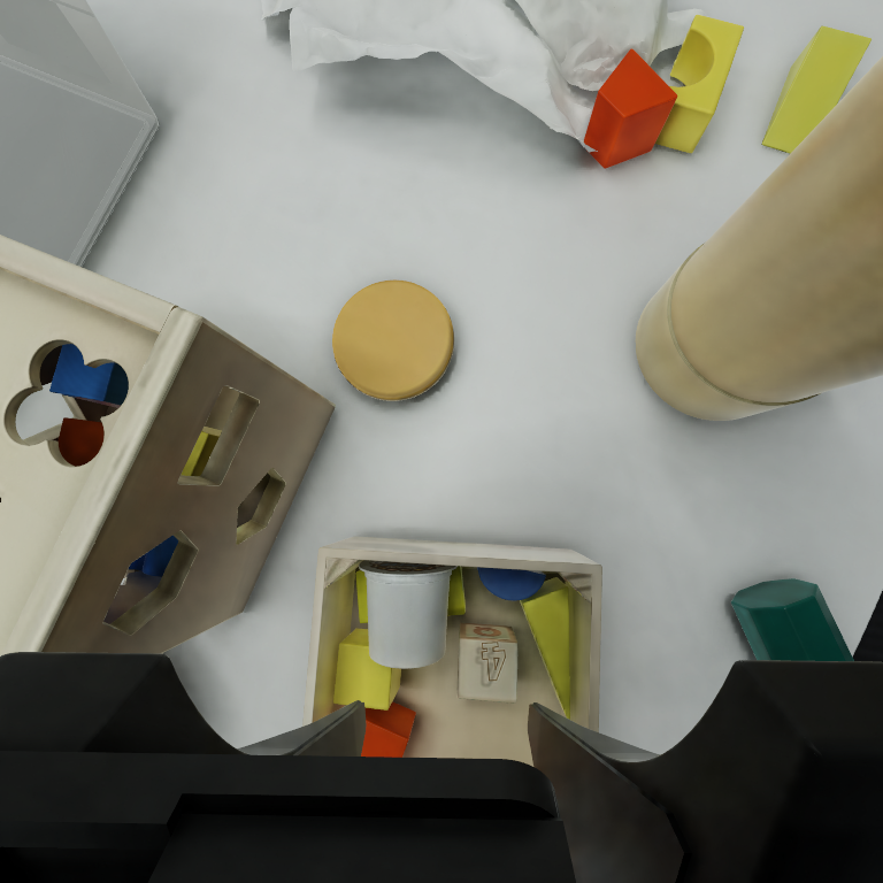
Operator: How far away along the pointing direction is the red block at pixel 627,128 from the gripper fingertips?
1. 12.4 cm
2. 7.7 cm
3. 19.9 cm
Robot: 3
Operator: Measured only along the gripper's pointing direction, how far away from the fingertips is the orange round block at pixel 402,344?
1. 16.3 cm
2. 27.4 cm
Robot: 1
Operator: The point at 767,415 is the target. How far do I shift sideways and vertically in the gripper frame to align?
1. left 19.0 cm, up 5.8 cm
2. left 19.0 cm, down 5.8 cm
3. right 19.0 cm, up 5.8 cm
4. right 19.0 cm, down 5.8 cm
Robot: 3
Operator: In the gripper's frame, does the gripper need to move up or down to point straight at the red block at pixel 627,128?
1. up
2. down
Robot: 1
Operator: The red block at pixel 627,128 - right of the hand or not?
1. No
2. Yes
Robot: 2
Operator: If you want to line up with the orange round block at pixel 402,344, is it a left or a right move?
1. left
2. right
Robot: 1
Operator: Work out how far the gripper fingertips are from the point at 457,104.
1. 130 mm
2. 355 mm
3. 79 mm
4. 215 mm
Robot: 2
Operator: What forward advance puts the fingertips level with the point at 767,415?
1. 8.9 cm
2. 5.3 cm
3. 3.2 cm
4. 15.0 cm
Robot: 4
